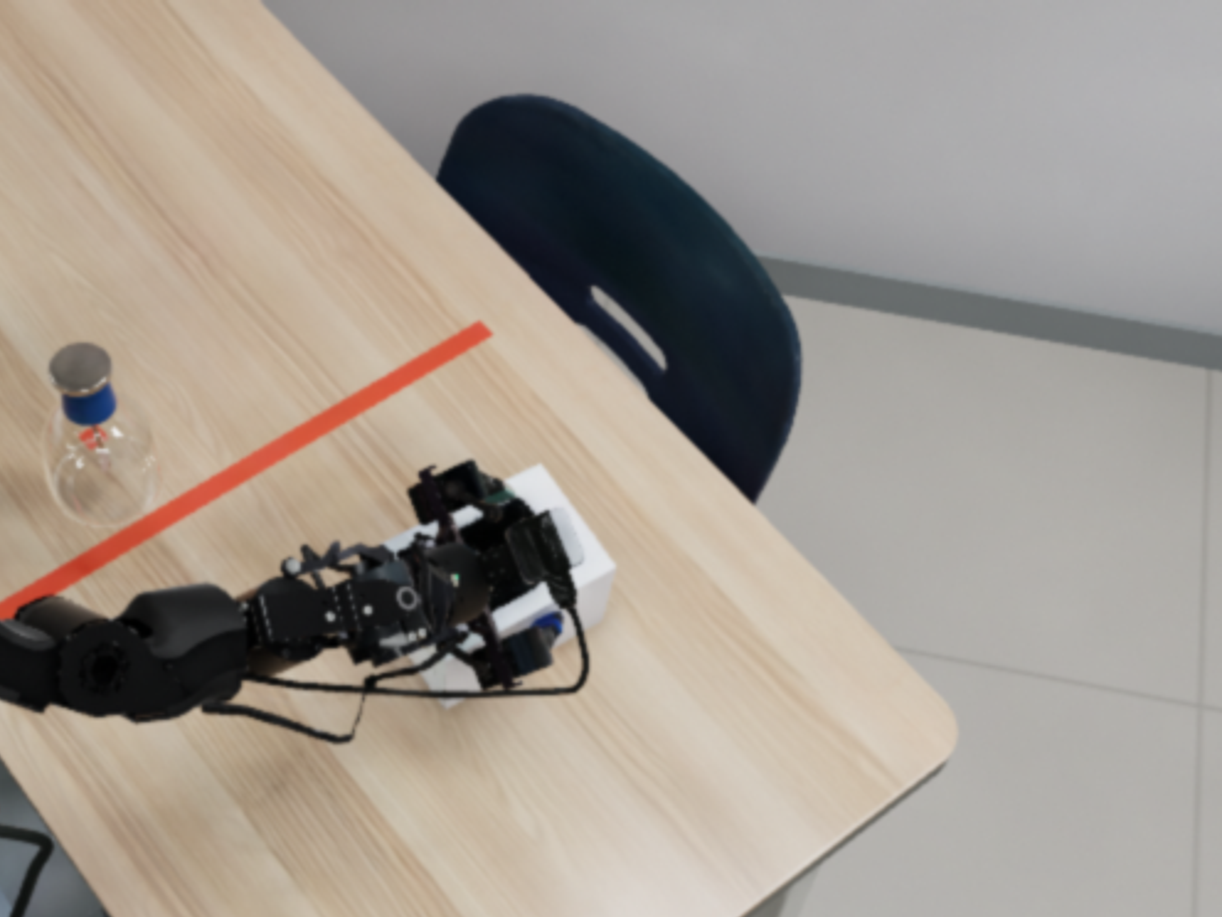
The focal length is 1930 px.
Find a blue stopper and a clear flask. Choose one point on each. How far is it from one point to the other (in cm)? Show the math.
Blue stopper: at (89, 393), depth ~ 142.5 cm
Clear flask: at (112, 452), depth ~ 147.7 cm
Offset across the image ~ 4.0 cm
Depth offset = 147.7 - 142.5 = 5.2 cm
Total distance = sqrt(offset across the image**2 + depth offset**2) = sqrt(4.0**2 + 5.2**2) = 6.6 cm
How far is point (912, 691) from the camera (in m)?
1.489
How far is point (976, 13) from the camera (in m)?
2.142
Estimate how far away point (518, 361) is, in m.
1.640
